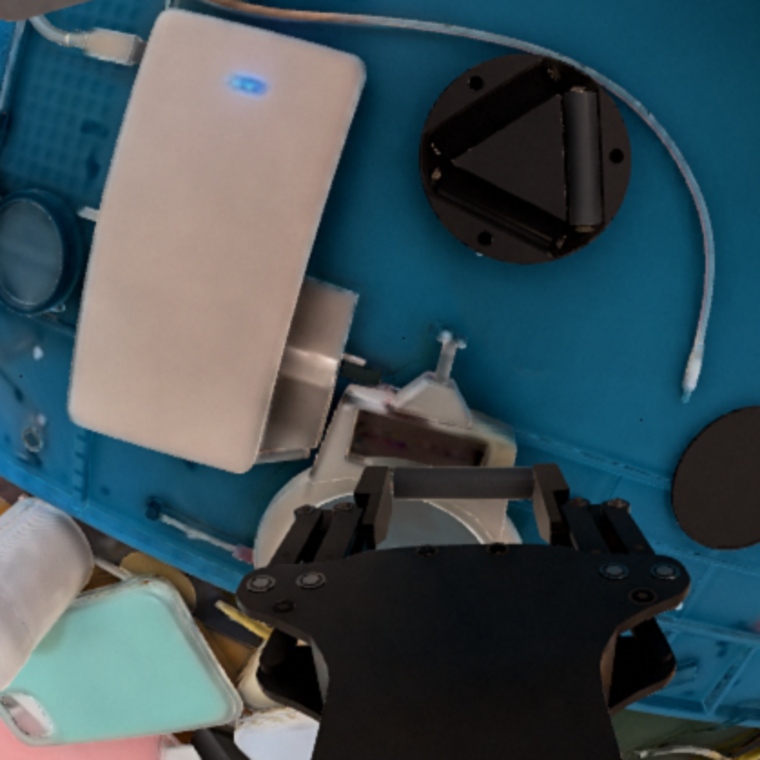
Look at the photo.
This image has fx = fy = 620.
Prompt: Would the white power bank at [227, 127] remain out ahead of the end effector after it moves 0.5 in forward? Reply YES or NO.
Response: YES.

Prompt: In the picture from the camera on the wrist, what's the up/down difference between the white power bank at [227, 127] and the gripper's direction line?
Response: 4 in up.

Prompt: do i go right to grab the white power bank at [227, 127]? Reply YES or NO.
Response: NO.

